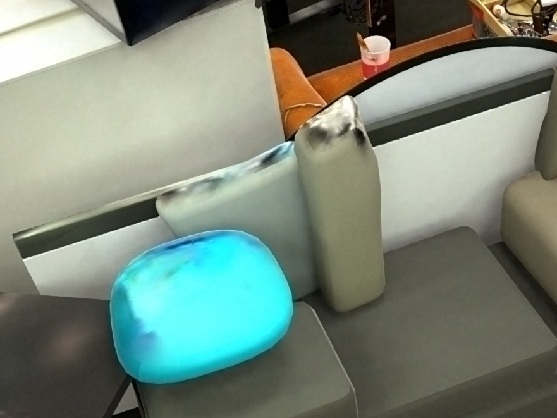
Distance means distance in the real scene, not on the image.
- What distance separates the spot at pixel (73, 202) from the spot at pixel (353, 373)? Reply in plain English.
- The actual distance between the spot at pixel (73, 202) and the spot at pixel (353, 373) is close to 0.84 m.
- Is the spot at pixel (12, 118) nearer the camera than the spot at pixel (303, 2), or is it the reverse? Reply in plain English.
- Looking at the spot at pixel (12, 118) and the spot at pixel (303, 2), the camera sits closer to the spot at pixel (12, 118).
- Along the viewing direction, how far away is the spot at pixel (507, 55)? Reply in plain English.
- The z-distance from the camera to the spot at pixel (507, 55) is 2.11 m.
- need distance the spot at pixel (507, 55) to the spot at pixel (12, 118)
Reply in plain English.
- The vector from the spot at pixel (507, 55) to the spot at pixel (12, 118) has a length of 1.15 m.
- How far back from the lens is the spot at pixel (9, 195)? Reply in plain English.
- Along the camera's viewing axis, the spot at pixel (9, 195) is 2.26 m out.
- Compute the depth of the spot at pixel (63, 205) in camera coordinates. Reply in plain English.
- The distance from the camera to the spot at pixel (63, 205) is 2.34 m.
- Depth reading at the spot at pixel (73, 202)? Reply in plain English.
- Looking through the camera, the spot at pixel (73, 202) is about 2.34 m away.
